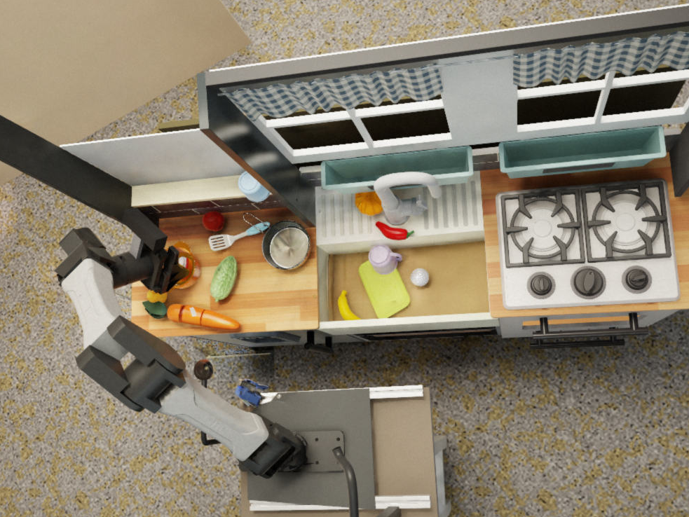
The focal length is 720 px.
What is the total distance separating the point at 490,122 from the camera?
110.6cm

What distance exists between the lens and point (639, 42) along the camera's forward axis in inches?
33.10

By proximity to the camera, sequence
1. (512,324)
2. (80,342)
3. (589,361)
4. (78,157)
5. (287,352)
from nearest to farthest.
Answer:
(78,157)
(512,324)
(589,361)
(287,352)
(80,342)

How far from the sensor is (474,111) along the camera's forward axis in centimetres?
106.1

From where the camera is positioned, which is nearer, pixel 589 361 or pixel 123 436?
pixel 589 361

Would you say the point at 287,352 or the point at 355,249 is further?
the point at 287,352

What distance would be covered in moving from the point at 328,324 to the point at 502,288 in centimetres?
33.3

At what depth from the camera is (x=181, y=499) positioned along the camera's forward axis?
1914mm

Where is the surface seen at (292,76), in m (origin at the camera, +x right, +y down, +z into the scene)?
(-0.064, -0.226, 0.893)

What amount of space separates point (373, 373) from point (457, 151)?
802mm

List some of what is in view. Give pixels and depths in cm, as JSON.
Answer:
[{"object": "spatula", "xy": [229, 239], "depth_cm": 143.5}, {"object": "green cutting board", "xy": [390, 298], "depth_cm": 142.2}, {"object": "silver metal pan", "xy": [280, 251], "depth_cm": 140.8}, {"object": "tap spout", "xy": [384, 194], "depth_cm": 120.7}, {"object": "knob", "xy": [592, 279], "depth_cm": 123.4}, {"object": "purple cup", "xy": [384, 260], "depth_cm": 139.6}]

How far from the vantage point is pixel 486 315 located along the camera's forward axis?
4.293 feet

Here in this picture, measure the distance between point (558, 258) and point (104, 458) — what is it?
137.3 centimetres

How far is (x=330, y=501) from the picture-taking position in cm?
128.5

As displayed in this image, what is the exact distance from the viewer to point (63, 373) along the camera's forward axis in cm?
206.1

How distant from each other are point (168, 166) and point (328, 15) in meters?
1.00

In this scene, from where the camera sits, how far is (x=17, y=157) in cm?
104.7

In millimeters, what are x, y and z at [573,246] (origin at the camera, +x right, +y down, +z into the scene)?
(405, -22, 1273)
